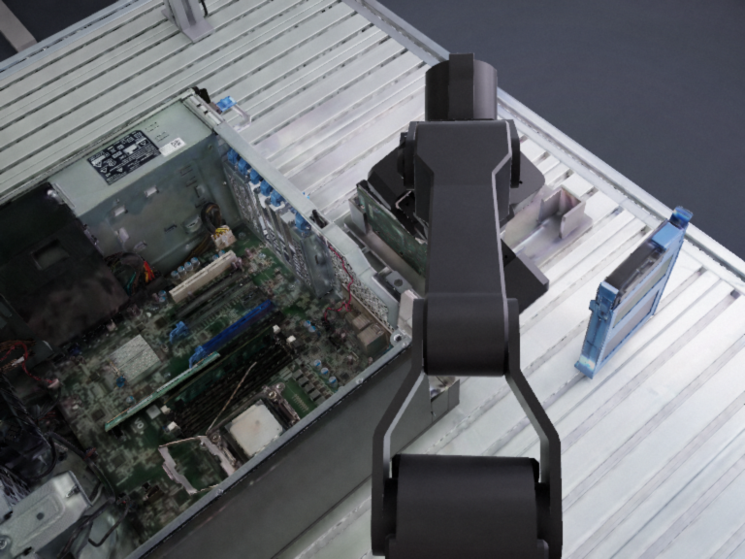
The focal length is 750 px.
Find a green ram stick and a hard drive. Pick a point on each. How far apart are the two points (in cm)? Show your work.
Green ram stick: pixel (201, 364), depth ~ 77.8 cm
Hard drive: pixel (644, 267), depth ~ 66.4 cm
Offset across the image ~ 43.2 cm
Depth offset = 77.8 - 66.4 = 11.4 cm
Distance = sqrt(offset across the image**2 + depth offset**2) = sqrt(43.2**2 + 11.4**2) = 44.7 cm
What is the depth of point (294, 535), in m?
0.69
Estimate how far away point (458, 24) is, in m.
2.37
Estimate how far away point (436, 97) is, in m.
0.57
